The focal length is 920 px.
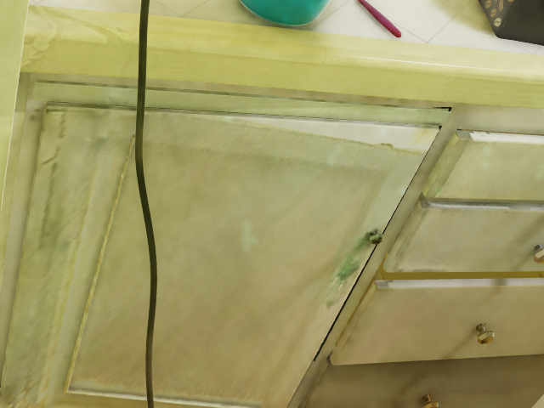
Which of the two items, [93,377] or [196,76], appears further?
[93,377]

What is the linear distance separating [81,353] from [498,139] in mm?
651

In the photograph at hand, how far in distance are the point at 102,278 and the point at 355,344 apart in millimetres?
443

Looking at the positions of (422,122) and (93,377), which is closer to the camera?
(422,122)

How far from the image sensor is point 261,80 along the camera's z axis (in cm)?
101.5

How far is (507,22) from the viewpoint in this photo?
1153mm

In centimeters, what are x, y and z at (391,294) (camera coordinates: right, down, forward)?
(17.7, 13.4, 136.0)

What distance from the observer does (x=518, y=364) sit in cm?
165.2

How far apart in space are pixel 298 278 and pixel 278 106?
0.332 metres

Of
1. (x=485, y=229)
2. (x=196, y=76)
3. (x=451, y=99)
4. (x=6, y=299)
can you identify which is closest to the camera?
(x=196, y=76)

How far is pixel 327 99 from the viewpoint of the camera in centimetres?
108.0

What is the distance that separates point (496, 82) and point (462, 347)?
0.579 m

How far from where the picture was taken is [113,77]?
38.53 inches

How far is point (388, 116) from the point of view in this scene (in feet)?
3.670

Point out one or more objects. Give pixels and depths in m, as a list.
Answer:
- purple spoon [395, 33]: 1.096 m

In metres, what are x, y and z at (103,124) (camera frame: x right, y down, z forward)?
(-0.185, -0.087, 1.007)

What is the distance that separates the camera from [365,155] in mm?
1151

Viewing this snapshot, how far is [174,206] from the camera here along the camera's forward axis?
3.723ft
